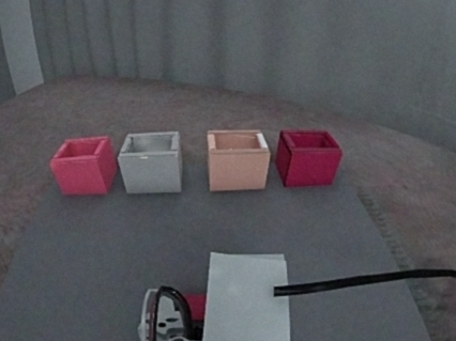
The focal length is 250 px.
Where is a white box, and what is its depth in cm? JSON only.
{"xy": [149, 161], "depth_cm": 24.5}
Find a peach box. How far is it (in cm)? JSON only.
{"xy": [233, 160], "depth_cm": 25.0}
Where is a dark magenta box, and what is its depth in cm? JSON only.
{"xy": [291, 161], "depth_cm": 25.5}
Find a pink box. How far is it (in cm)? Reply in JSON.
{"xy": [81, 159], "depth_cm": 23.9}
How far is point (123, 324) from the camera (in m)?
0.155
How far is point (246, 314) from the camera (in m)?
0.076
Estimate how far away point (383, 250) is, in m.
0.200
